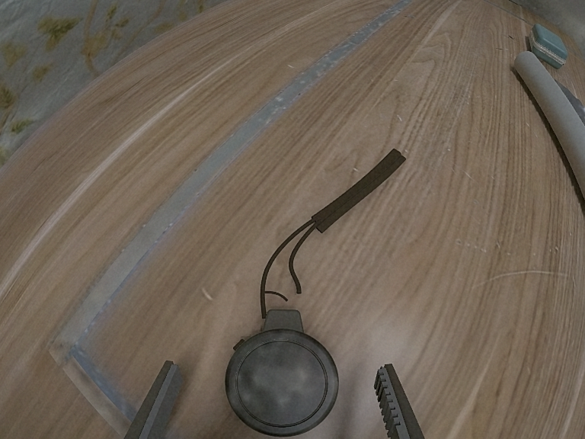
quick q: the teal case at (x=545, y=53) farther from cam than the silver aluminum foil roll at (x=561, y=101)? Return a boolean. True
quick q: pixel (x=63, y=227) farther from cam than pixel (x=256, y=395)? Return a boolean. True
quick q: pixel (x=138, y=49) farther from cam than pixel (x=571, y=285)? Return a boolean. True
